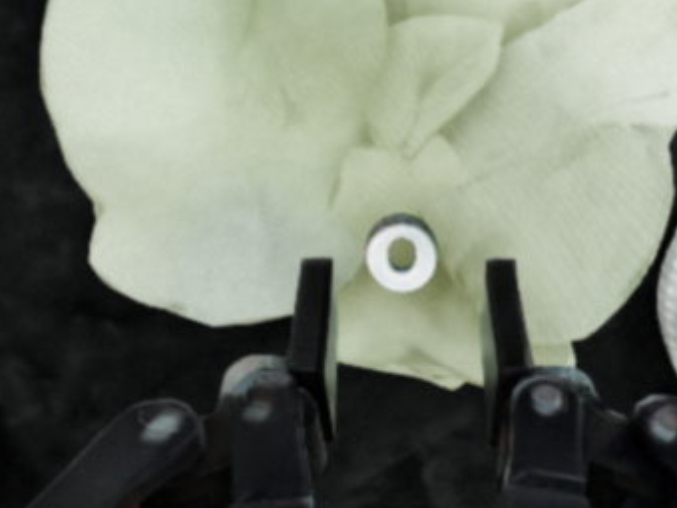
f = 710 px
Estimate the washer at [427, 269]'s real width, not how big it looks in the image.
2.0 centimetres
